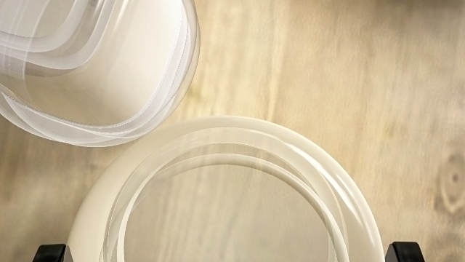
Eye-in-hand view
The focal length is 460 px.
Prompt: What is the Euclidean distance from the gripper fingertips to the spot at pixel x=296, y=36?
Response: ~3.4 inches.

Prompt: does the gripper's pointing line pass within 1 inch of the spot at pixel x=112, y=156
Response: Nope.

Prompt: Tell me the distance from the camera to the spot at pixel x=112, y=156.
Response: ~7.1 inches.

